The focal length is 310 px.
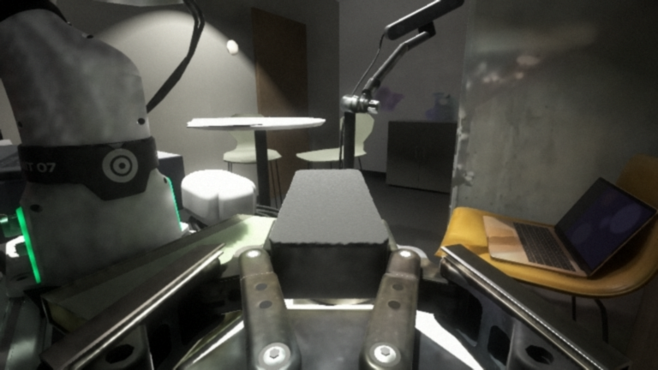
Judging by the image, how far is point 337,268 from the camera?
12.7 cm

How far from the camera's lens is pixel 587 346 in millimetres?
73

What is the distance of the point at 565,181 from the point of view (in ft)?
3.493

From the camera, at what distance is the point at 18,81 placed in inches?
10.39

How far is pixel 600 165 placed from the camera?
100.5 cm

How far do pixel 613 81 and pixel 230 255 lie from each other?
1.232 m

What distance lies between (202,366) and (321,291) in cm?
6.2

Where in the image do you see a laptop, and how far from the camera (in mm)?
(596, 213), 844 mm

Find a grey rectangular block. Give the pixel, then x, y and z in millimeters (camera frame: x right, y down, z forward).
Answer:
(310, 241), at (-7, 23, 124)

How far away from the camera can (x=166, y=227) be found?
36.6cm

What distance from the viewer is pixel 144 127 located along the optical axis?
1.098 ft

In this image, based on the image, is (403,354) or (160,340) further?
(160,340)

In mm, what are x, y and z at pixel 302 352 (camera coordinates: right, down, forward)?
(-7, 43, 79)

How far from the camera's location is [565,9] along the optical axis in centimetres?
96.5

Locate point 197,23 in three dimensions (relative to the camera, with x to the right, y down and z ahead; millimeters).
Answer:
(-162, -199, 376)

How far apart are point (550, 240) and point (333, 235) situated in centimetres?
104.6

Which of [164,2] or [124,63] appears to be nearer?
[124,63]

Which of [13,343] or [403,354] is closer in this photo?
[403,354]

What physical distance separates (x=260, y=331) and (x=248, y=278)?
0.080 ft
